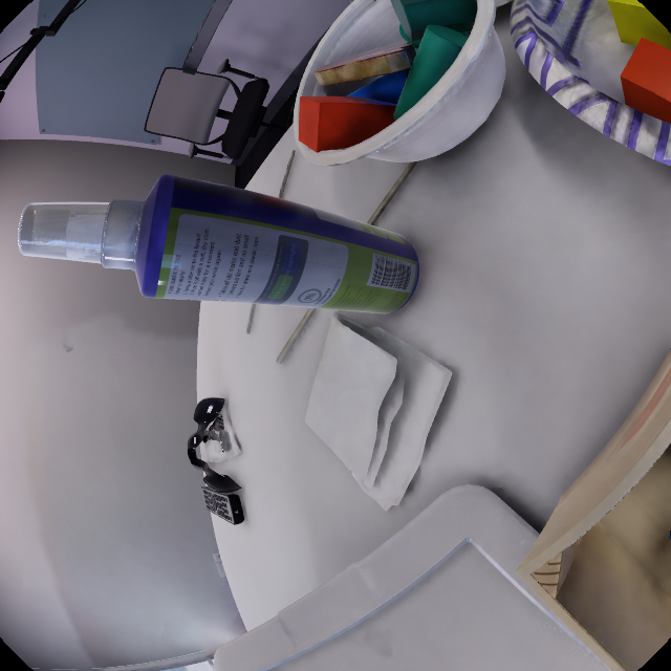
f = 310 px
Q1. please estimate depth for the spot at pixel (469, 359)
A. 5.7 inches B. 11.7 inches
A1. A. 5.7 inches

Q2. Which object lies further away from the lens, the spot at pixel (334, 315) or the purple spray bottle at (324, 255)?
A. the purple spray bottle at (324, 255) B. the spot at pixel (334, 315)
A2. B. the spot at pixel (334, 315)

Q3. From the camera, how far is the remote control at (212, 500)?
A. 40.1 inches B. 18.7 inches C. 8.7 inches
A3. B. 18.7 inches

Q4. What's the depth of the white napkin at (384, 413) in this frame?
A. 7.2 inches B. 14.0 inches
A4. A. 7.2 inches

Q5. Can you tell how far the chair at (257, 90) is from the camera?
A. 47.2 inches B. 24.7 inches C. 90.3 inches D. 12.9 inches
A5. A. 47.2 inches

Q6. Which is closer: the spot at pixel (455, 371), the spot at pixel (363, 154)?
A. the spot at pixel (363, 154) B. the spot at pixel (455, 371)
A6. A. the spot at pixel (363, 154)

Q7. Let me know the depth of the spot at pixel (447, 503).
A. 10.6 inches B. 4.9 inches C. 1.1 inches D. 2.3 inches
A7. B. 4.9 inches

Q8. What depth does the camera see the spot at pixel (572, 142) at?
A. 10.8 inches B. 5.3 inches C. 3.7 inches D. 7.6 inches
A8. C. 3.7 inches

